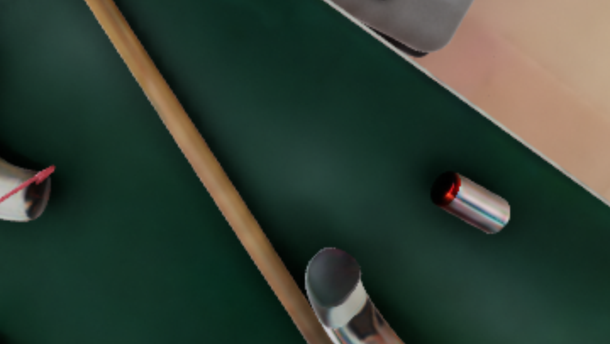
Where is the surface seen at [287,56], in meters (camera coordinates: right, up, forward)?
(-0.006, 0.034, 0.111)

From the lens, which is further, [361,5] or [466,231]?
[361,5]

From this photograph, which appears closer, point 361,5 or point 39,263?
point 39,263

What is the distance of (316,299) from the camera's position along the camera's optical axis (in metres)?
0.115

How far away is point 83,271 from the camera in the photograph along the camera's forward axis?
0.422ft

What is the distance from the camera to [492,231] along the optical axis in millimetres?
126

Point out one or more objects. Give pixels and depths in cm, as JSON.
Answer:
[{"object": "long wooden stick", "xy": [209, 168], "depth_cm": 11.4}]

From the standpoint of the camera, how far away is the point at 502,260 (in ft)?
0.462

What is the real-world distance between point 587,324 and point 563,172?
0.171 ft

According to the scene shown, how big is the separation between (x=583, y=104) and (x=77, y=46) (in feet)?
3.442

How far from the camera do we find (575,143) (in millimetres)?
955

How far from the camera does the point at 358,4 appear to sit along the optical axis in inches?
24.52

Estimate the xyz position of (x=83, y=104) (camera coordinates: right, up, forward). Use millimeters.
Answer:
(-64, 20, 110)

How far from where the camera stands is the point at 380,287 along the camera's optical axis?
0.460ft

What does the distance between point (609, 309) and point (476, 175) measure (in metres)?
0.063

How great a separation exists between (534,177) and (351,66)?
0.210 feet

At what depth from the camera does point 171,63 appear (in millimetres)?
109

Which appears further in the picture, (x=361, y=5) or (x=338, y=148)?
(x=361, y=5)
